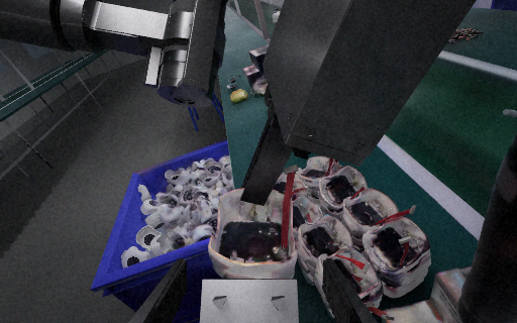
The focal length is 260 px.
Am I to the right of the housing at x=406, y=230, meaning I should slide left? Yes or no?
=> no
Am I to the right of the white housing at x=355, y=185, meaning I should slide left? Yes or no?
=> no
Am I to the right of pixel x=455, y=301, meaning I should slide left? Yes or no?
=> no
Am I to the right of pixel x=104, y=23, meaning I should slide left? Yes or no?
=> yes
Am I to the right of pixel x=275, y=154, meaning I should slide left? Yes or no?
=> no
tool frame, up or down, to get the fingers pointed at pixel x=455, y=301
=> down
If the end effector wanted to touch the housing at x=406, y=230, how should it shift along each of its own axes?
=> 23.5 centimeters to the right / 5.0 centimeters down / 21.9 centimeters forward
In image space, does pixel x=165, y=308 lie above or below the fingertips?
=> below
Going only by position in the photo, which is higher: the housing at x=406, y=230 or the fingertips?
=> the housing at x=406, y=230
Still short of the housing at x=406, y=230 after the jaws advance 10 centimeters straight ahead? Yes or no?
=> yes
